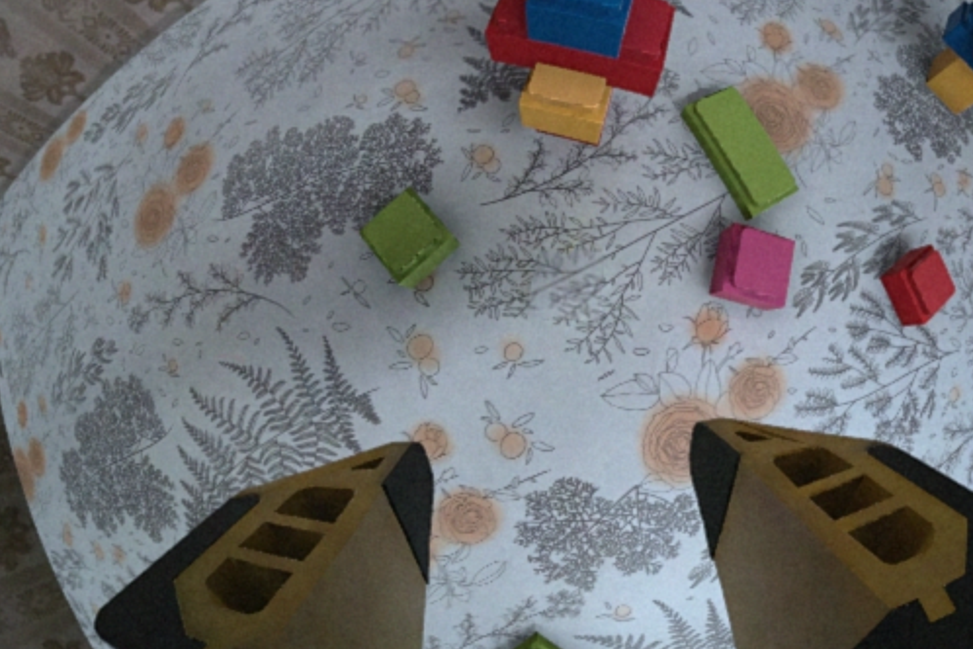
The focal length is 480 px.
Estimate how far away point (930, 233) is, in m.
0.219
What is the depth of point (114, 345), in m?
0.215
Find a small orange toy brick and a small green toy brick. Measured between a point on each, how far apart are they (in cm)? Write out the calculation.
Small orange toy brick: at (958, 92), depth ~ 21.6 cm
Small green toy brick: at (411, 225), depth ~ 19.7 cm
Offset across the image ~ 33.7 cm
Depth offset = 21.6 - 19.7 = 1.9 cm
Distance = sqrt(offset across the image**2 + depth offset**2) = sqrt(33.7**2 + 1.9**2) = 33.8 cm
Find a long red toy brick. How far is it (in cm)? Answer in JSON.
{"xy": [510, 16], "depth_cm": 14.8}
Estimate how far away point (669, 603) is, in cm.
19.5
